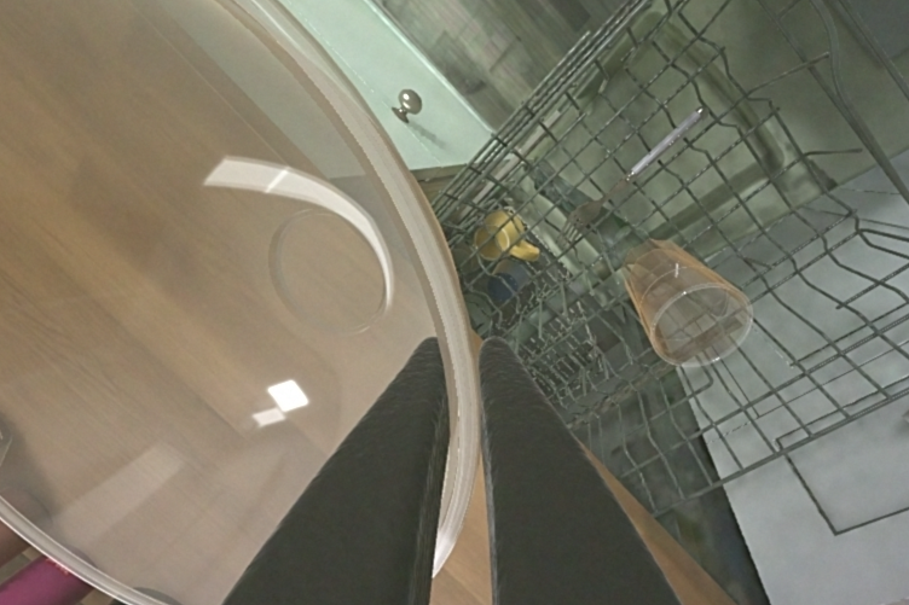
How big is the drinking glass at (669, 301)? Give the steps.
True span ≈ 14.4 cm
Edges: (621, 266), (735, 349)
Span in pixels = √((735 - 621)² + (349 - 266)²) = 141 px
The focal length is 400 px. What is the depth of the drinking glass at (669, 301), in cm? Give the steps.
Distance from the camera = focal length × true span / span in pixels = 400 × 14.4 / 141 = 40.9 cm
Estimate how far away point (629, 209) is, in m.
0.74
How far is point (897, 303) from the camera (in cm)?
44.8
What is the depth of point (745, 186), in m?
0.60
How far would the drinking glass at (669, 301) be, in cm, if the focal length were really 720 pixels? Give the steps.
Distance from the camera = focal length × true span / span in pixels = 720 × 14.4 / 141 = 73.5 cm
